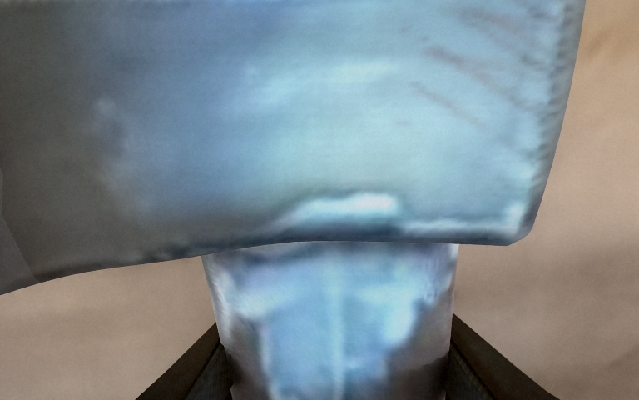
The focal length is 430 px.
**Question:** What's the range from the camera to the surface at (324, 315)?
**Answer:** ~6.6 centimetres

**Question:** Determine whether the surface at (2, 334) is located at a distance greater than 20 centimetres from the camera. (yes/no)
**Answer:** no

**Question:** What depth would a depth sensor at the camera report for the surface at (532, 391)?
**Answer:** ~6.1 centimetres

**Question:** Compare the surface at (198, 369) with the surface at (616, 306): which one is closer to the camera?
**Answer:** the surface at (198, 369)

**Question:** How far into the scene is the surface at (299, 339), counting from the camera?
**Answer:** ~6.9 centimetres

**Question:** Range to the surface at (146, 254)?
**Answer:** ~6.4 centimetres

